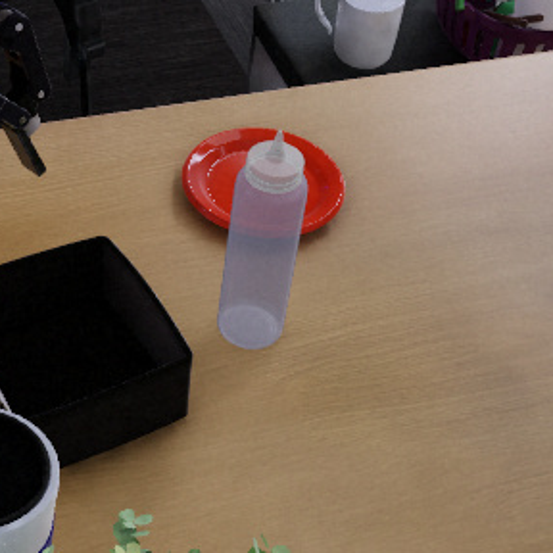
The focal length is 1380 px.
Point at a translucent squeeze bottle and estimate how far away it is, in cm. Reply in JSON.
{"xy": [267, 225], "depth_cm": 94.3}
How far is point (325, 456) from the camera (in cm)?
97.3
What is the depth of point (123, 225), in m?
1.12
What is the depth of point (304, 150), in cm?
118.9
